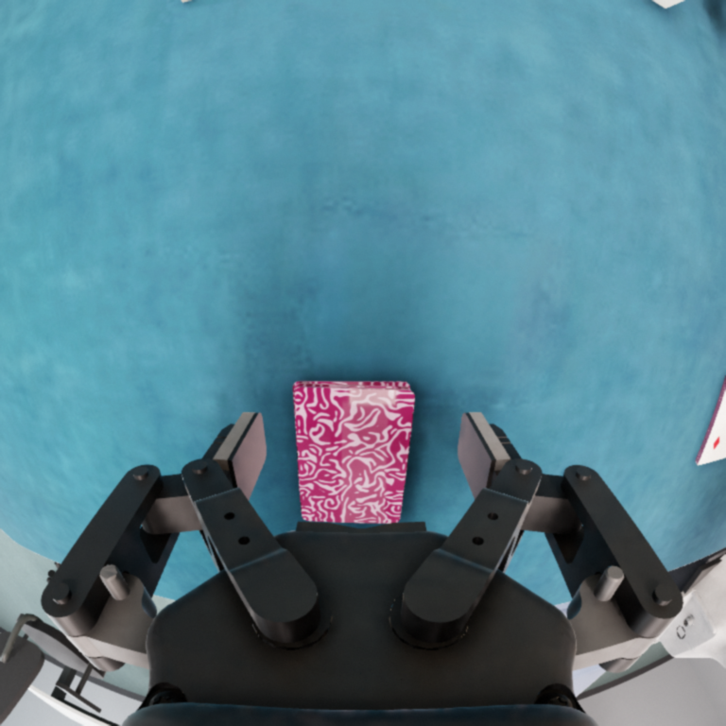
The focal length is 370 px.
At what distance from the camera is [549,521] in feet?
0.310

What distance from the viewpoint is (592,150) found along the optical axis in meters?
0.138

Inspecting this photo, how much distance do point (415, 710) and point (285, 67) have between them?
0.200 m

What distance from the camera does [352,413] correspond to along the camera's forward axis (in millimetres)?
177

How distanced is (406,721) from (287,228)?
16.5 cm

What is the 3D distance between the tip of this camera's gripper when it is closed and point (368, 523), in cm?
9.6

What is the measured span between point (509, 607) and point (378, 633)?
0.083ft

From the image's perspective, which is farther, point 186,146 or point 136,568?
point 186,146

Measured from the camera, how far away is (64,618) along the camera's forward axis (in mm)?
43

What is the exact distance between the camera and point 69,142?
5.11 inches

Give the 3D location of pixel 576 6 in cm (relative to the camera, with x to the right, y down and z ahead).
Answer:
(11.5, -19.2, 10.7)

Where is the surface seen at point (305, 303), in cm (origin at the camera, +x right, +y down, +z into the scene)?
(-2.6, -2.7, 16.6)

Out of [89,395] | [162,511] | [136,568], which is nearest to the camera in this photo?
[136,568]

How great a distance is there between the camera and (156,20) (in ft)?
0.359

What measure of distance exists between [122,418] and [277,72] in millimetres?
204

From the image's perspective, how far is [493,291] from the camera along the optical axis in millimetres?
164

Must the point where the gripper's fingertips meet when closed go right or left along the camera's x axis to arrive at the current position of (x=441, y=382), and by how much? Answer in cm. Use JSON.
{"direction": "right", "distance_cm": 4.0}

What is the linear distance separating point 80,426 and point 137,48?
0.746ft

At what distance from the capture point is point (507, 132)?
138 millimetres

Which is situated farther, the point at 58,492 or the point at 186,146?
the point at 58,492

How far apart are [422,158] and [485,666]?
0.172 metres

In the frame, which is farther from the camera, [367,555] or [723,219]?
[723,219]

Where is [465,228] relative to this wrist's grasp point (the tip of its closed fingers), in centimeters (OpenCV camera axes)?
(4.7, -8.8, 0.6)

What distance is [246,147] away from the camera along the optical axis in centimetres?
14.0

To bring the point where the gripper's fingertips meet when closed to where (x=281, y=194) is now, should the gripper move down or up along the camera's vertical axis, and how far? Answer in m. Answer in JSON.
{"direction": "up", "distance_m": 0.102}

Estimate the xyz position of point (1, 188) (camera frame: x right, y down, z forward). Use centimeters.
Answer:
(-22.8, -11.0, 13.3)

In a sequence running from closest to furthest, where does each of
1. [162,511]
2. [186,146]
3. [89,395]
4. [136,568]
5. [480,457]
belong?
[136,568]
[162,511]
[480,457]
[186,146]
[89,395]
